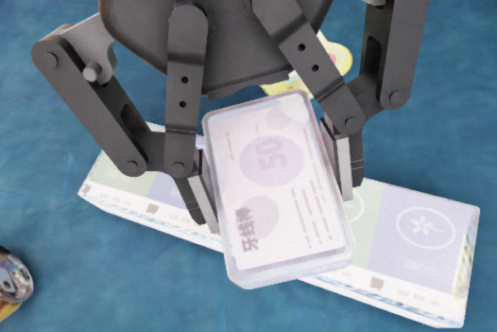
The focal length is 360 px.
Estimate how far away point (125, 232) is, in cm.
30.5
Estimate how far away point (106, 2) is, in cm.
11.3
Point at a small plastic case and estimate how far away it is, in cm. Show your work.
Position in the image: (254, 144)
Edge pixels: (255, 99), (296, 278)
Size in the image = √((296 - 255)² + (278 - 99)²) = 184 px
Actual size ≈ 9.2 cm
Distance = focal length · actual size / size in the image = 360 · 9.2 / 184 = 18.0 cm
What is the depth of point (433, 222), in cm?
22.9
